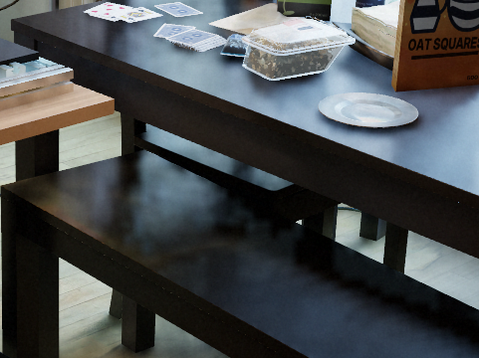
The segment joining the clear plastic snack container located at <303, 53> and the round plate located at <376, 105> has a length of 0.18 metres.
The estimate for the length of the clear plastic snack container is 0.20 metres.
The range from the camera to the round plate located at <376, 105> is 2.59 metres.
